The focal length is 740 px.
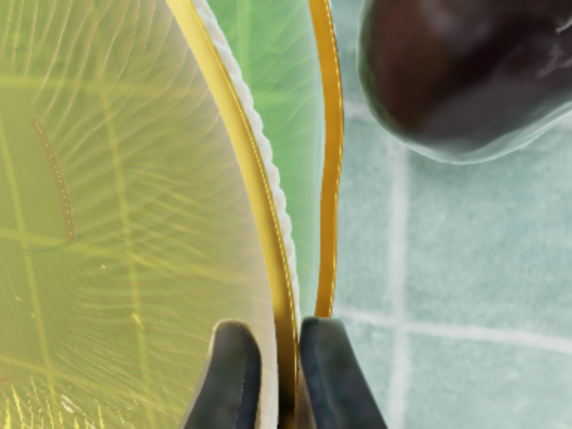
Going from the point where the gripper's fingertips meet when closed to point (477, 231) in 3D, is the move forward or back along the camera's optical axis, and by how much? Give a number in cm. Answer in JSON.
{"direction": "forward", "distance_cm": 4.0}

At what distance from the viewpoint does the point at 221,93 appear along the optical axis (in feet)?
0.287

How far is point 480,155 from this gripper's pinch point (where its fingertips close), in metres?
0.045

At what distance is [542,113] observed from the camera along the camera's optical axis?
0.108 metres

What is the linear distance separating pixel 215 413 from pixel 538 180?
0.283ft

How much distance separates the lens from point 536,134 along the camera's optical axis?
11.7cm

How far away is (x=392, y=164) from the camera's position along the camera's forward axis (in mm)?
150

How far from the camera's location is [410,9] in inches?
4.09

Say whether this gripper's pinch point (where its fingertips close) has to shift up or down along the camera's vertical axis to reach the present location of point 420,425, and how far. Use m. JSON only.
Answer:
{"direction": "down", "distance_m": 0.027}

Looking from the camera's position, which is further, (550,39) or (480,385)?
(480,385)

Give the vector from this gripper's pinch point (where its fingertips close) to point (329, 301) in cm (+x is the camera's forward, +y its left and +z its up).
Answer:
(1.8, -0.8, 0.7)

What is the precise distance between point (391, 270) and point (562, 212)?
1.44 inches

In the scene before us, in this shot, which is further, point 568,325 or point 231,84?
point 568,325

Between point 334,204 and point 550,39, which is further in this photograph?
point 334,204

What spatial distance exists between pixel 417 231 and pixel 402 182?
0.011 m

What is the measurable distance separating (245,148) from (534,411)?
10.8cm

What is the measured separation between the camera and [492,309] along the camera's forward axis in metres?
0.157

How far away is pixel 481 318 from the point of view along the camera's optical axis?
0.158 meters

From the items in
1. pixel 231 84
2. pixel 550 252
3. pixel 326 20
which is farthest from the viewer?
pixel 550 252

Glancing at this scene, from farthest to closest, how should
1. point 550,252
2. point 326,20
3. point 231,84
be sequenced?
point 550,252, point 326,20, point 231,84

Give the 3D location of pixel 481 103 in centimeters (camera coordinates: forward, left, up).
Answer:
(10.6, -2.8, 1.6)

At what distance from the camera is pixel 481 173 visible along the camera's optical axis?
0.479 feet

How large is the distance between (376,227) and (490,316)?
0.100 feet

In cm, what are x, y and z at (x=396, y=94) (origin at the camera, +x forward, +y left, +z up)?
(11.2, -1.7, 1.8)

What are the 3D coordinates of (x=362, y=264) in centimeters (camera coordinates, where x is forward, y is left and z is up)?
(16.3, -1.7, -1.1)

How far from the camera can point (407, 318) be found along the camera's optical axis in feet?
0.536

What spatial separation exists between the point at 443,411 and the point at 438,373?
0.034ft
